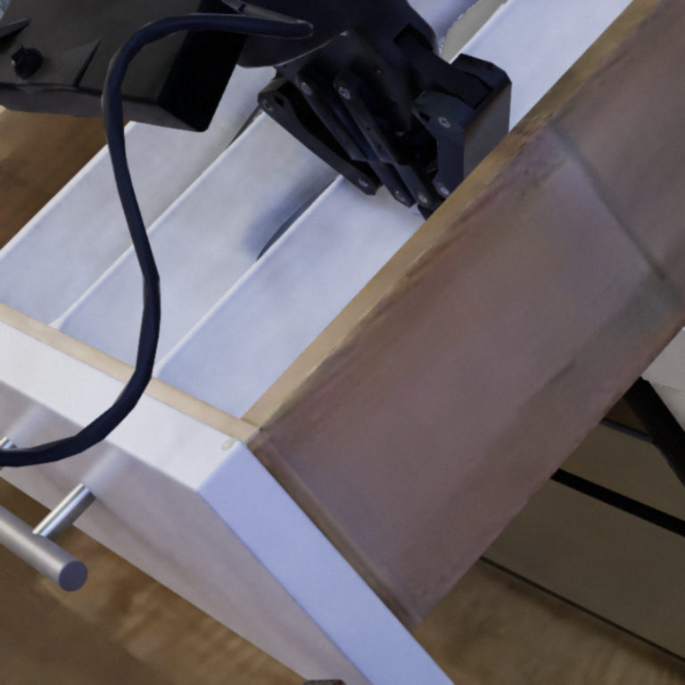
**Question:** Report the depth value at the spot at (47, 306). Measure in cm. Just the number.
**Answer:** 101.0

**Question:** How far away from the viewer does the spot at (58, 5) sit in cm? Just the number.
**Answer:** 75.6

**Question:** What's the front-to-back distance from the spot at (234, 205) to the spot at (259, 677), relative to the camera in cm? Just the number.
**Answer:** 109.4

